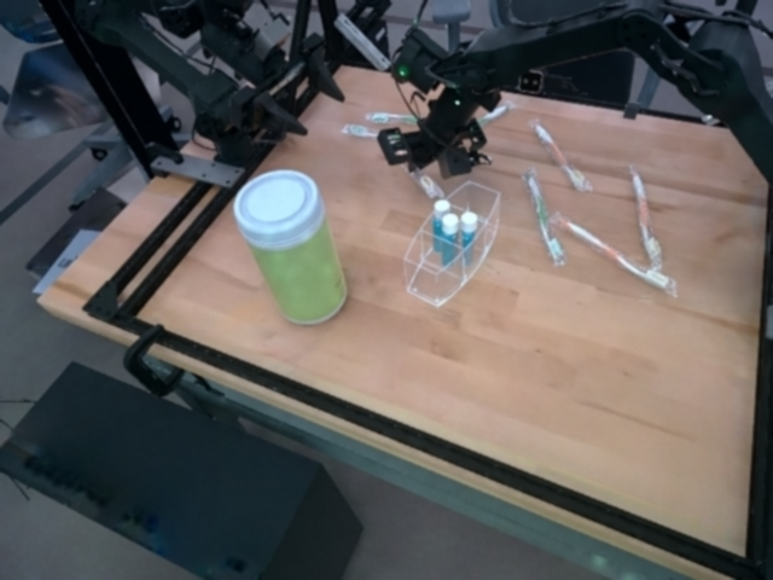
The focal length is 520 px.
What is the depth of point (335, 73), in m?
1.141
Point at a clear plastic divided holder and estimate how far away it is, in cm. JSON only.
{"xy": [429, 273], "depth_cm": 70.2}
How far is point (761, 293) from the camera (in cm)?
71.5
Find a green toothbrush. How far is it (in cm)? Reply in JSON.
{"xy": [550, 242], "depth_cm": 78.7}
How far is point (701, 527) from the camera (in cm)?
55.9
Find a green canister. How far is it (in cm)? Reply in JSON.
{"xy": [284, 250], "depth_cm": 62.2}
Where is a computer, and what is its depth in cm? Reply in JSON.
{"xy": [219, 492], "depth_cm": 91.3}
